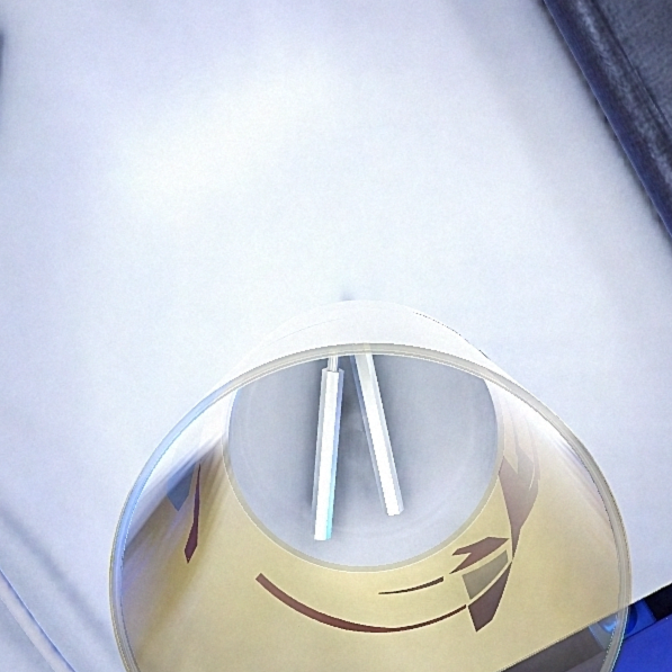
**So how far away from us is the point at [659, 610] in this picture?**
857 mm

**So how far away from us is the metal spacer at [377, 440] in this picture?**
203 mm

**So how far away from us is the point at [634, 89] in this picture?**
177 mm

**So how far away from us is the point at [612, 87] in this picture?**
178 mm

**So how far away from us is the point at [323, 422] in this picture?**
203 mm

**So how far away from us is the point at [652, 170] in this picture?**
182 mm

